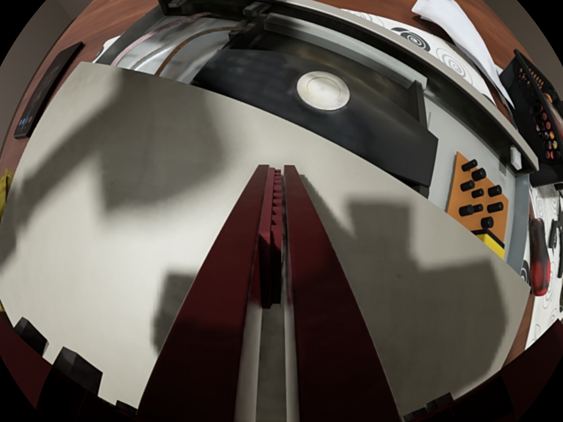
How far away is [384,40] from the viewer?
11.0 centimetres

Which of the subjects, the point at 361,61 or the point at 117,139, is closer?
the point at 117,139

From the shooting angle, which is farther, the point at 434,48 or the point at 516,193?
the point at 434,48

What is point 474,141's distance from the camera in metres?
0.133

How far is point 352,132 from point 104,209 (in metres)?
0.128

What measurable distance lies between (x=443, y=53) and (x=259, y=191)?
0.981 feet

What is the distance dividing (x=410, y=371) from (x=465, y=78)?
29.7 centimetres

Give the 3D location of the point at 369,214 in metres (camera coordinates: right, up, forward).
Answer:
(0.037, -0.002, 0.085)

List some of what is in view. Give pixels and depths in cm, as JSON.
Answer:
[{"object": "white paper towel", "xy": [462, 44], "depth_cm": 14.8}]

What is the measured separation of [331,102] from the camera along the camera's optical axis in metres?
0.098

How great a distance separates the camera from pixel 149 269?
7.9cm

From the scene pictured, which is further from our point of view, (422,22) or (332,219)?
(422,22)

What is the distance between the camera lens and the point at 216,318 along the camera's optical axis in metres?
0.020

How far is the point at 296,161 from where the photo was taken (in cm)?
8.8

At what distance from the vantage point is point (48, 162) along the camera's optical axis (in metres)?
0.087

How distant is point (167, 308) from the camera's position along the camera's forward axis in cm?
7.7

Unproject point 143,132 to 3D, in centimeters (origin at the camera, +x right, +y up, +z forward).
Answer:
(-7.0, 3.9, 9.0)

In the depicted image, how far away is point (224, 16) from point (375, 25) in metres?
0.143
